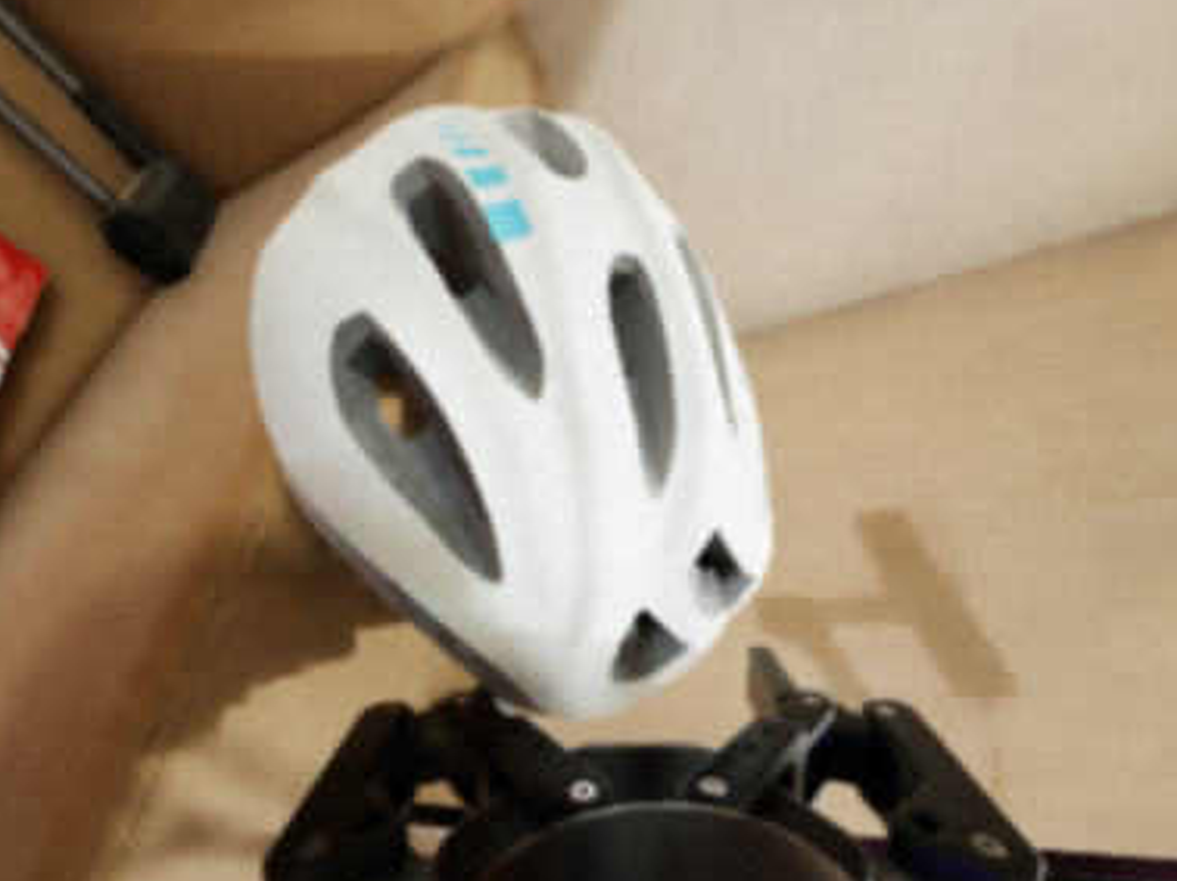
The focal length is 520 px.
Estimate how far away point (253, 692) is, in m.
0.169
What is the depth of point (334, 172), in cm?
13.8
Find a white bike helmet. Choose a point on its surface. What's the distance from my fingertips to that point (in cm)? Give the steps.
Where the fingertips would meet: at (631, 659), depth ~ 20.8 cm
White bike helmet: at (537, 306), depth ~ 11.7 cm
Ahead = object depth - fingertip depth = 11.7 - 20.8 = -9.1 cm
Right of the fingertips ~ -2.4 cm
Down from the fingertips ~ -10.2 cm
Distance = sqrt(ahead**2 + right**2 + down**2) = sqrt((-9.1)**2 + (-2.4)**2 + (-10.2)**2) = 13.9 cm
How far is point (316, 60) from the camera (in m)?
0.370
